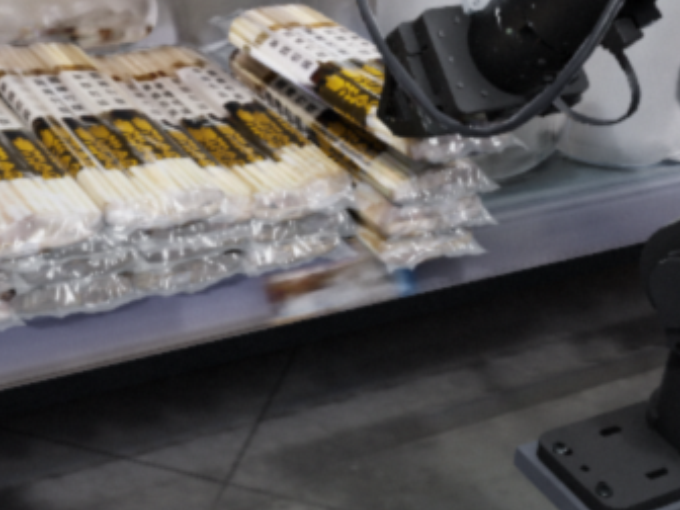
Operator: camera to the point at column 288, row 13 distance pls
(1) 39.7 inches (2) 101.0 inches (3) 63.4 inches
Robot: 1
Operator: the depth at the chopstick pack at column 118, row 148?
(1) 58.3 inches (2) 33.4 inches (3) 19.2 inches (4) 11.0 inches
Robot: 2
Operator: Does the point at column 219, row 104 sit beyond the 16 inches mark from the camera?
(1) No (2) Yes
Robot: 2
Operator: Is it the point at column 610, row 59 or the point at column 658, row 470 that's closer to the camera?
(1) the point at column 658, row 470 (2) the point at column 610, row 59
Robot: 1
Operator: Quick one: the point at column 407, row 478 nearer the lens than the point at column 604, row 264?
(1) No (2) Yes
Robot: 2
